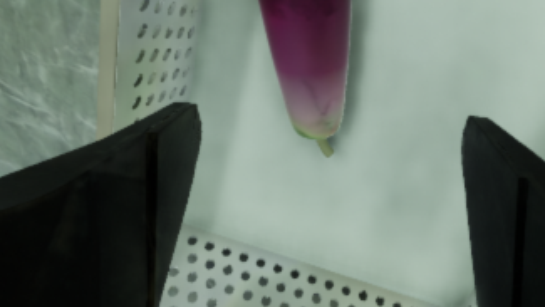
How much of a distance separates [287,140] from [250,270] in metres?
0.088

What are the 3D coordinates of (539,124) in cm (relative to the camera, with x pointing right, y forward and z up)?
(12.9, 27.8, 1.4)

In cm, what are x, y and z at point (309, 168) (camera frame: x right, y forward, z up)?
(2.1, 33.0, -0.8)

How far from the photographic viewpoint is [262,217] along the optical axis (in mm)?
362

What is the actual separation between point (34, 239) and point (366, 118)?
22.8 centimetres

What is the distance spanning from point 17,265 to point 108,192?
0.028 metres

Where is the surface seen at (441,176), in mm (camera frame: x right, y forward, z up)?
(90, 310, -12)

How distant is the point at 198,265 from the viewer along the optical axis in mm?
357

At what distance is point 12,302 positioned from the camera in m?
0.085

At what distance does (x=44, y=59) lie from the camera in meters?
0.336

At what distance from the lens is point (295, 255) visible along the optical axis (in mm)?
373

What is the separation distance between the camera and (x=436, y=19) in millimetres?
260

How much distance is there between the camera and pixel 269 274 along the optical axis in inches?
14.22

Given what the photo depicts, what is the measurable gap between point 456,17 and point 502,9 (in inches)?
0.77

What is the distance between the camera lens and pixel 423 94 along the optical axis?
11.16 inches

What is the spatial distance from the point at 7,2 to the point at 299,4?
0.168 meters

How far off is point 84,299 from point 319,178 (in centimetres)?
23.4

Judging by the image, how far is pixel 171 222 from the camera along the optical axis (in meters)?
0.143
